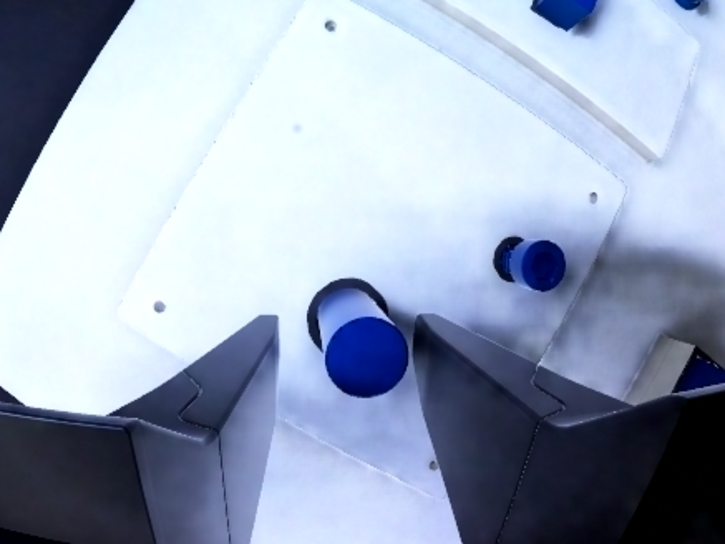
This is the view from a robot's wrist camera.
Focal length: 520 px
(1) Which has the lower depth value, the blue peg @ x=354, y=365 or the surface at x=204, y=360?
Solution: The surface at x=204, y=360.
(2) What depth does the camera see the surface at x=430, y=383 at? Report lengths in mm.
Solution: Approx. 96 millimetres.
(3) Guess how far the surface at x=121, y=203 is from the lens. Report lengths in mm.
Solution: Approx. 135 millimetres.
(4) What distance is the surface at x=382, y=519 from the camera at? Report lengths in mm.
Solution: Approx. 153 millimetres.
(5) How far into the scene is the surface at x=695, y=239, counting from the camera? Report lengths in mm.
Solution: Approx. 159 millimetres.
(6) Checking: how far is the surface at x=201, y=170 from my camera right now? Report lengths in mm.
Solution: Approx. 129 millimetres.
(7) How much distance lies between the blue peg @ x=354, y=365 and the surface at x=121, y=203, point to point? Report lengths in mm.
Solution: Approx. 86 millimetres.
